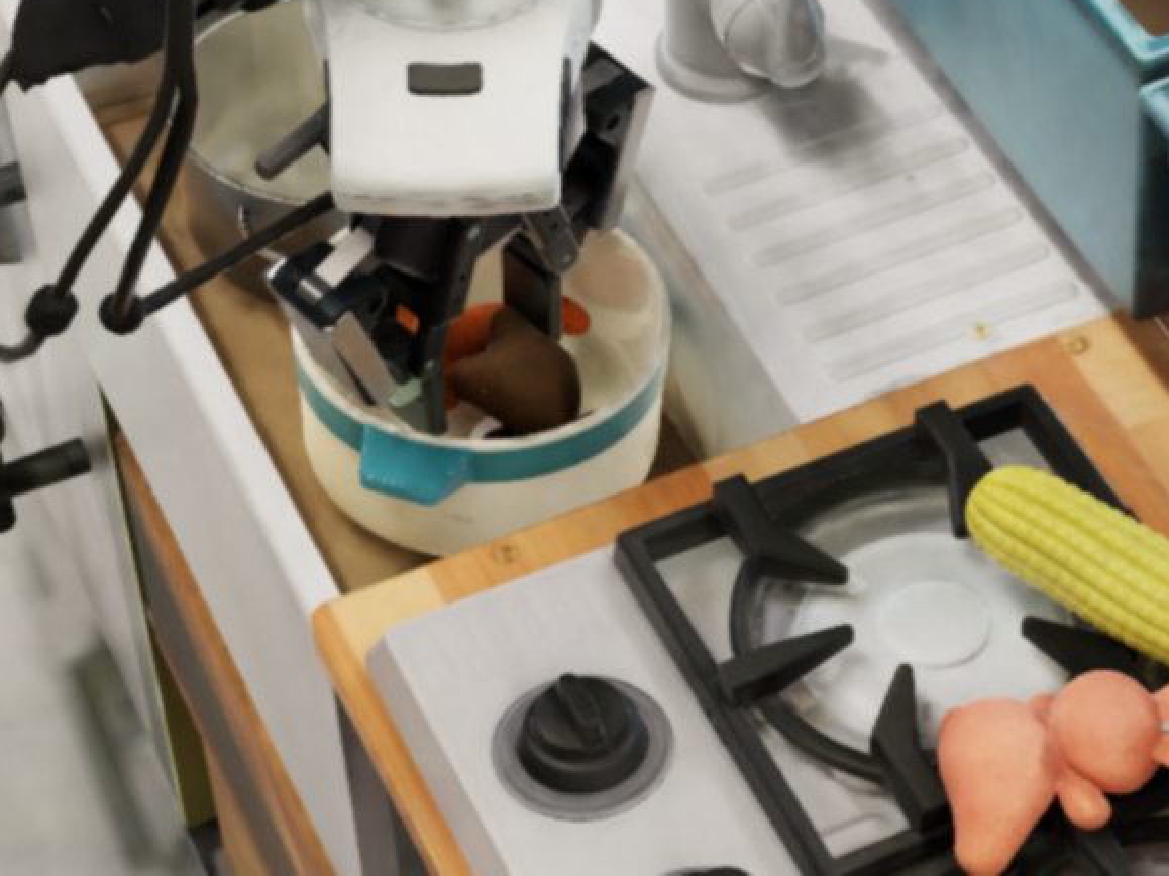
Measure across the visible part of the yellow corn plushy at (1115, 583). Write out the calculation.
True size ~ 3.1 cm
Edge pixels: (1092, 623), (1148, 529)
Size in the image = sqrt((1148 - 1092)**2 + (623 - 529)**2) = 109 px
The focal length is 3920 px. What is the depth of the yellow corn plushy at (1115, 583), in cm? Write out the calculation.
Distance = focal length * true size / size in the image = 3920 * 3.1 / 109 = 111.5 cm
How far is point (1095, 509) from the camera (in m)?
1.08
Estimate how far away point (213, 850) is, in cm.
172.5
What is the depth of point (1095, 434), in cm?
118.4
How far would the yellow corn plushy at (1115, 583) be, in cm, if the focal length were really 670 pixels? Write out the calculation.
Distance = focal length * true size / size in the image = 670 * 3.1 / 109 = 19.1 cm
